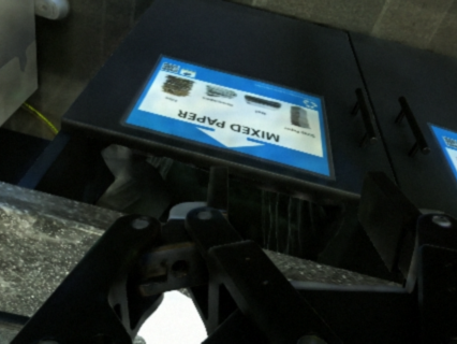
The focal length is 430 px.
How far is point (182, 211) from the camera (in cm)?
13.9
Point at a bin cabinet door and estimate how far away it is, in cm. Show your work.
Location: (225, 91)
Opposite edges: (109, 57), (376, 126)
Size in pixels = sqrt((376 - 109)**2 + (126 - 57)**2) = 276 px
Physical size ~ 43.0 cm
Distance from the camera = focal length * physical size / size in pixels = 430 * 43.0 / 276 = 67.0 cm
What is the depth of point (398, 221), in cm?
13.5
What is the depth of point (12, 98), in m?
1.14
